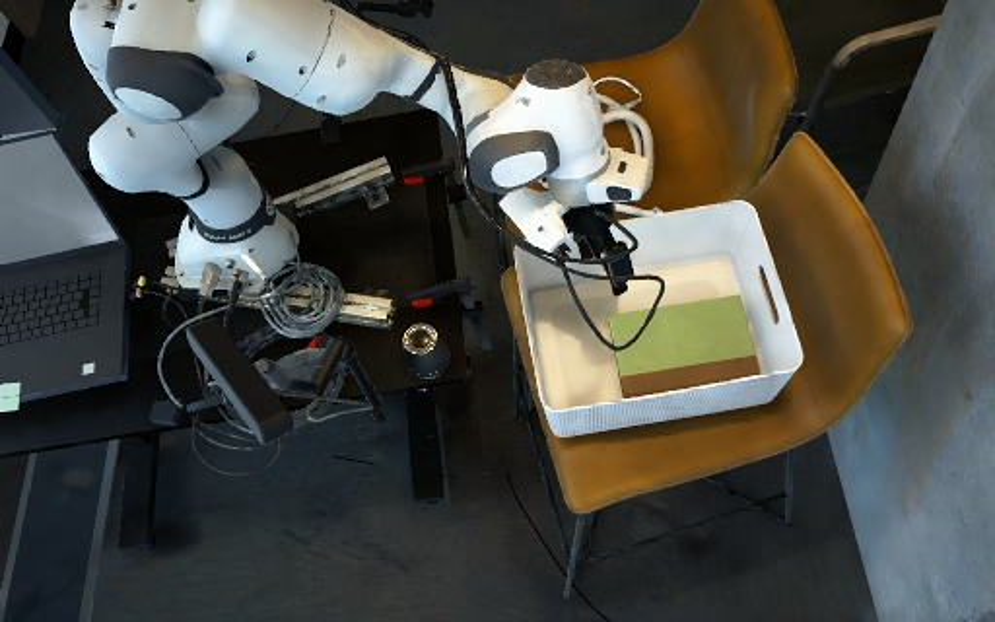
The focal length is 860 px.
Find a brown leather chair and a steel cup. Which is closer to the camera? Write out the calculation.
Brown leather chair: at (840, 267), depth ≈ 122.1 cm
Steel cup: at (430, 362), depth ≈ 139.5 cm
Depths: 122.1 < 139.5
Answer: brown leather chair
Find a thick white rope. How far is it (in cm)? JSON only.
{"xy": [607, 119], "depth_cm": 166.1}
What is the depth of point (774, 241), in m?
1.396
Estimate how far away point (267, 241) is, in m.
1.442
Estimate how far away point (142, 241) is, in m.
1.626
